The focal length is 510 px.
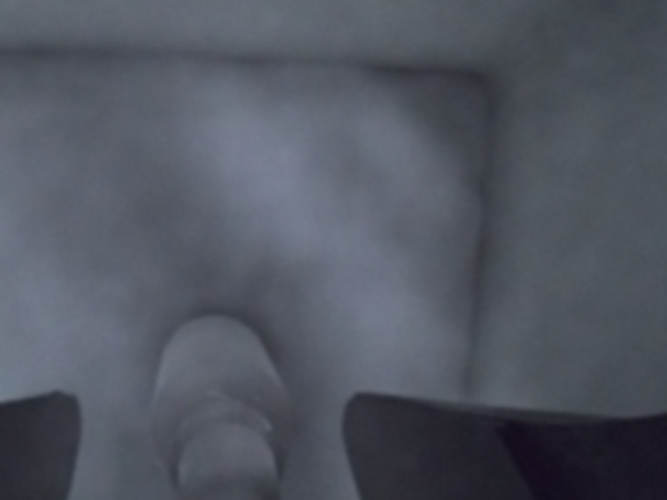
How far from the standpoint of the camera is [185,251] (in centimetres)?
14.1

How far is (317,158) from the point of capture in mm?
149

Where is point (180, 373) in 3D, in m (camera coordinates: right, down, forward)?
(-0.032, 0.025, 0.098)

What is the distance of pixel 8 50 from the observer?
0.403 feet

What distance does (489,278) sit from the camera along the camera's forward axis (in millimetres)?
159

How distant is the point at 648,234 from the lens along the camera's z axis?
0.115 meters

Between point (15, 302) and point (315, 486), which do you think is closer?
point (15, 302)

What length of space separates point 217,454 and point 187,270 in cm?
7.4

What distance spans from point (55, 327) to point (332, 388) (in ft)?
0.275

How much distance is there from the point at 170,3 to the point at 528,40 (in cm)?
8.2

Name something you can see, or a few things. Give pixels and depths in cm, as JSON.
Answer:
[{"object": "white bottle", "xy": [199, 351], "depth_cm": 10.7}]

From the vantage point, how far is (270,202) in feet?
0.481

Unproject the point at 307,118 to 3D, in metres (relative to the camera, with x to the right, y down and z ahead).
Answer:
(-0.010, -0.036, 0.148)

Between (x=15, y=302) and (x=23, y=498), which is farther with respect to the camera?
(x=15, y=302)

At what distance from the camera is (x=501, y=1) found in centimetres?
11.6

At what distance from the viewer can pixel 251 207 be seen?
14.5 cm

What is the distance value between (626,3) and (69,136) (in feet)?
0.409
